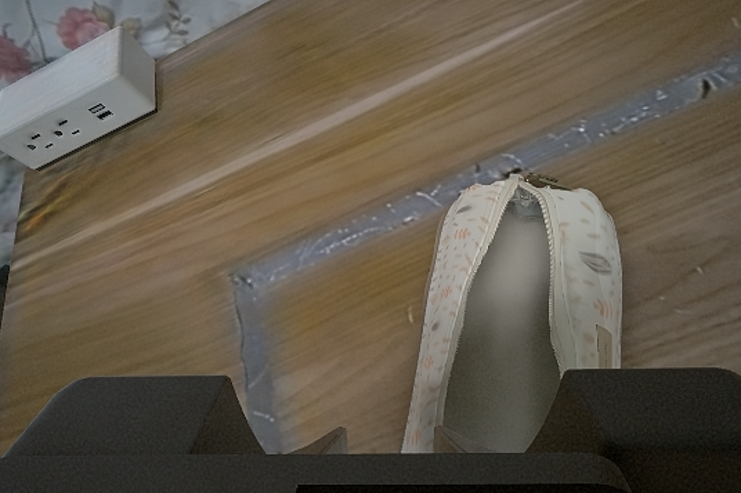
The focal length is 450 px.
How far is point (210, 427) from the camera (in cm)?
4.7
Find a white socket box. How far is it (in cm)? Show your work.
Position in the image: (120, 84)
Endpoints: (50, 63), (94, 143)
Size in pixels = √((94 - 50)² + (143 - 63)²) = 91 px
Actual size ≈ 8.0 cm
Distance = focal length × actual size / size in pixels = 450 × 8.0 / 91 = 39.6 cm
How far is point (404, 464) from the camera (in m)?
0.040
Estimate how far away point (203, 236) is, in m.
0.330
